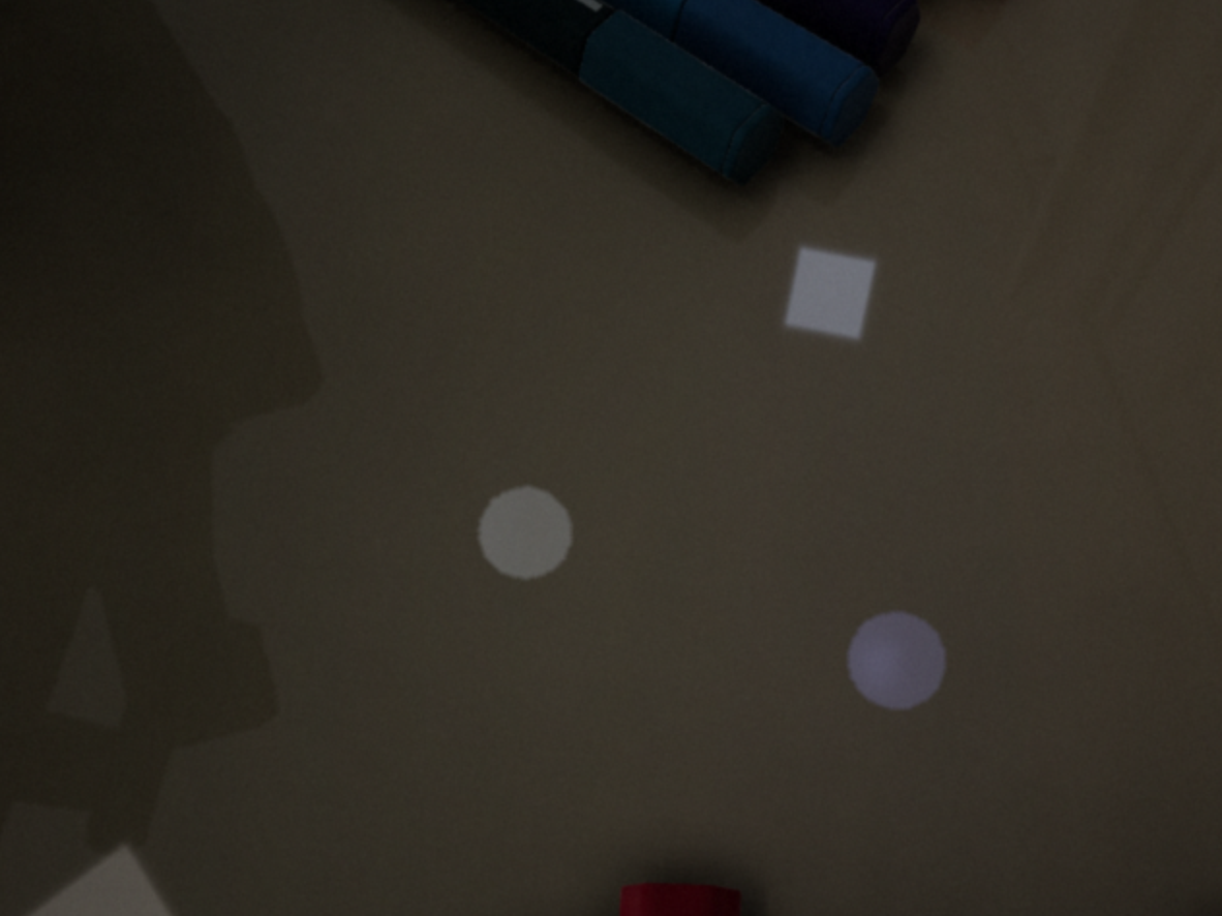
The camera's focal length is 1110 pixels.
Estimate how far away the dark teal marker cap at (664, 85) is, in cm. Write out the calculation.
Real size ≈ 2.8 cm
Edges: (588, 35), (770, 156)
Apparent size = √((770 − 588)² + (156 − 35)²) = 219 px
Depth = focal length × real size / apparent size = 1110 × 2.8 / 219 = 14.2 cm
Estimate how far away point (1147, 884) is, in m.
0.113
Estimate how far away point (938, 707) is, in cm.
12.0
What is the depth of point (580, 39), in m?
0.145
